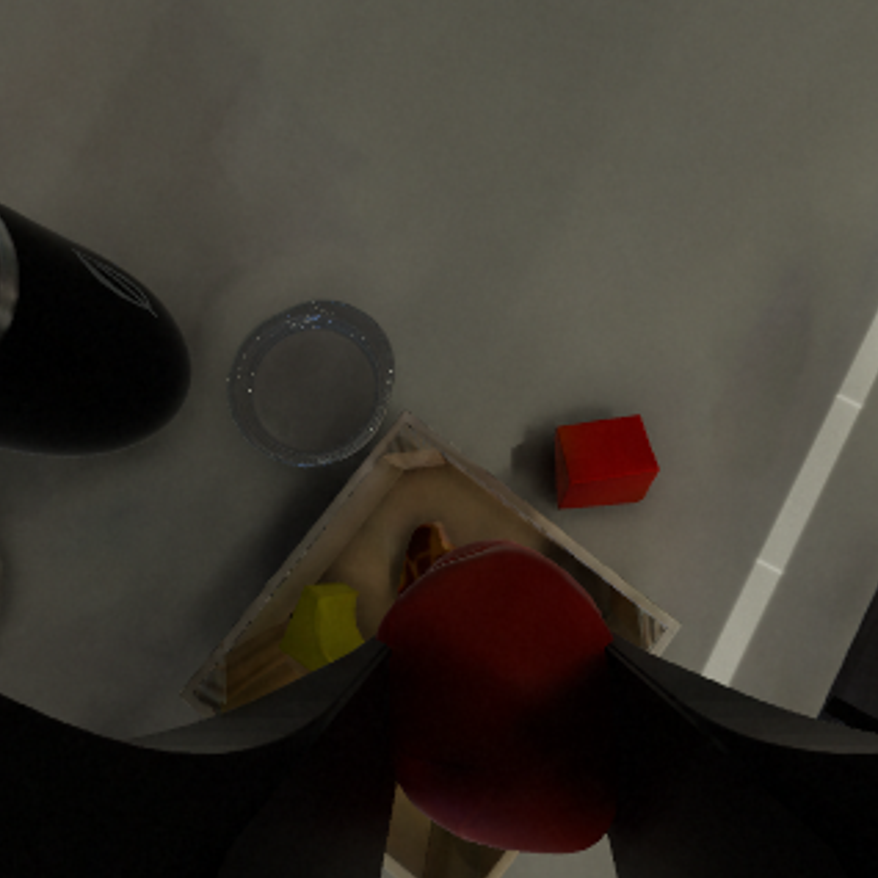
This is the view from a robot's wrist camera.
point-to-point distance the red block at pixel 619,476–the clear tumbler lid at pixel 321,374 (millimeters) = 154
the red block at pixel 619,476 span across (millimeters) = 43
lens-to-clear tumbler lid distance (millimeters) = 249
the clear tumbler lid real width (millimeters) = 83
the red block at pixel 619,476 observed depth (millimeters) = 212
